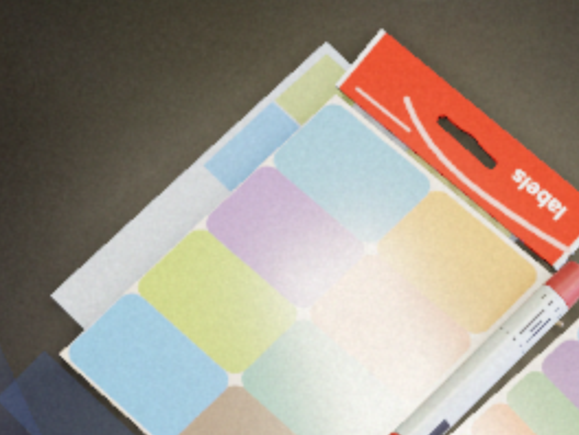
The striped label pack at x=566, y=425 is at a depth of 1.2 m.
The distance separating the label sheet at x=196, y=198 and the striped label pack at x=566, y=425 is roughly 0.2 m.
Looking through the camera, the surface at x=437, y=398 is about 1.2 m away.
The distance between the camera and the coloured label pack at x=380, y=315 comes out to 1.3 m.
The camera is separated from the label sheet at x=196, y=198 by 1.3 m.
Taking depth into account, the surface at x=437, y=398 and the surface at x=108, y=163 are 0.2 m apart.
